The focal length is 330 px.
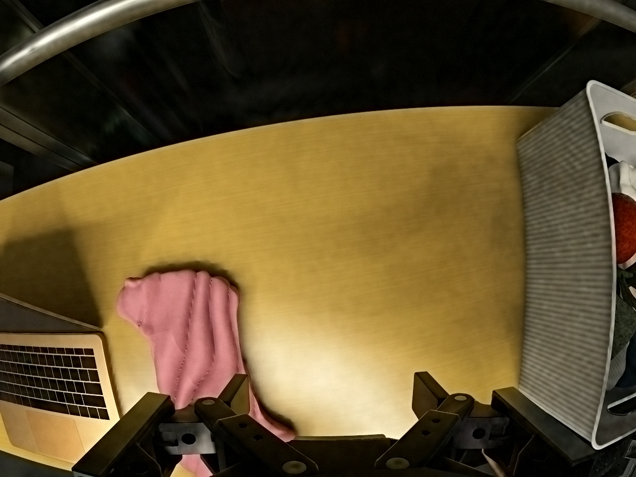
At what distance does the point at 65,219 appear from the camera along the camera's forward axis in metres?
0.365

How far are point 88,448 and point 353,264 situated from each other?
0.466m

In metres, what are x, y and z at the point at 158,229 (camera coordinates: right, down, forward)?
(-0.194, -0.011, 0.366)

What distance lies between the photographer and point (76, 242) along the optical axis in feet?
1.187

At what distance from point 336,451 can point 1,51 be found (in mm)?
496

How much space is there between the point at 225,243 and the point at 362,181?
175 millimetres

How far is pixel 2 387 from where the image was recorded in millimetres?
322

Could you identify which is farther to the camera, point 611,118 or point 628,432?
point 611,118

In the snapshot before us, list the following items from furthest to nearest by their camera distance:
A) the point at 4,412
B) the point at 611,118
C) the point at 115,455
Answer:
the point at 611,118 → the point at 4,412 → the point at 115,455

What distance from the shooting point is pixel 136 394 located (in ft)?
1.128

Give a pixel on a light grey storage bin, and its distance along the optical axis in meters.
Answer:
(570, 230), 0.278 meters

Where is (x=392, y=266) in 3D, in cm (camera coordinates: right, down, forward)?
(8.6, 3.2, 36.7)

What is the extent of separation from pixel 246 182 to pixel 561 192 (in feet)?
1.199

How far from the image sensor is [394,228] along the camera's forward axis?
0.372 metres

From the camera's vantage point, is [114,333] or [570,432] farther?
[114,333]

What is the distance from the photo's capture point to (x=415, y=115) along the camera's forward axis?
38.7 cm

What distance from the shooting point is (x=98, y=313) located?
35.3 cm

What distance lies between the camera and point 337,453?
0.267 feet
